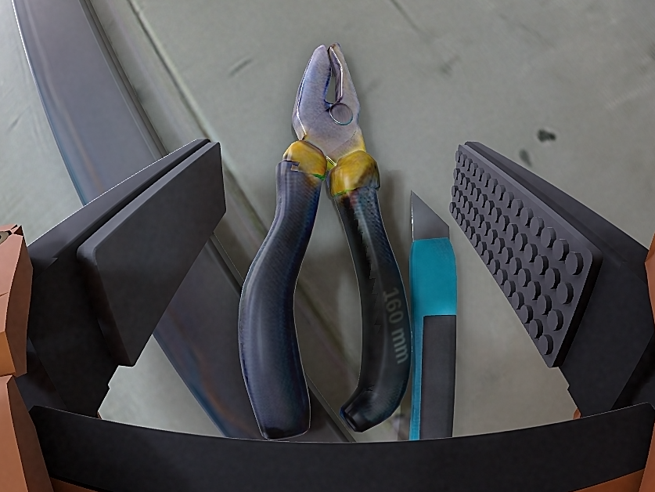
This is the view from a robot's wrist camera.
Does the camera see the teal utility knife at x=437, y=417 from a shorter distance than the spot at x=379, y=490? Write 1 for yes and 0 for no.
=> 0
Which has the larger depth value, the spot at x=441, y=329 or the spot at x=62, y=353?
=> the spot at x=441, y=329
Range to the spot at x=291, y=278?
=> around 140 mm
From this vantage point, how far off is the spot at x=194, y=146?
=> around 90 mm
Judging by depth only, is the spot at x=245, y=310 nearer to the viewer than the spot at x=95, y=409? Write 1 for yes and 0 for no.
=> 0
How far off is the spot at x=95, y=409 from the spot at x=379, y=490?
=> around 45 mm
